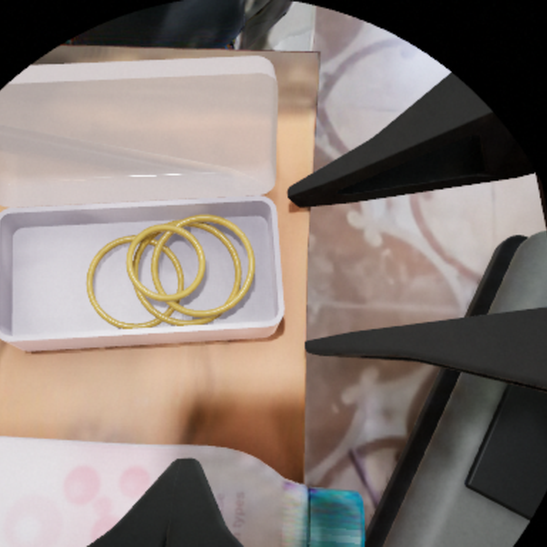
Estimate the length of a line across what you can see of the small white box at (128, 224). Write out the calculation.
True span ≈ 8.0 cm
Opposite edges: (122, 61), (134, 344)
Span in the image = sqrt((134 - 122)^2 + (344 - 61)^2) = 283 px
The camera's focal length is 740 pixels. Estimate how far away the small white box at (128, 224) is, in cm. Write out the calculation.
Distance = focal length * true span / span in the image = 740 * 8.0 / 283 = 20.9 cm
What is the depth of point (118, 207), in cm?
22.1
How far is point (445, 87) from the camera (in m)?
0.198
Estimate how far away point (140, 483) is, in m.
0.213
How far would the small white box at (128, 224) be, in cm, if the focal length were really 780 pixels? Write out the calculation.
Distance = focal length * true span / span in the image = 780 * 8.0 / 283 = 22.0 cm
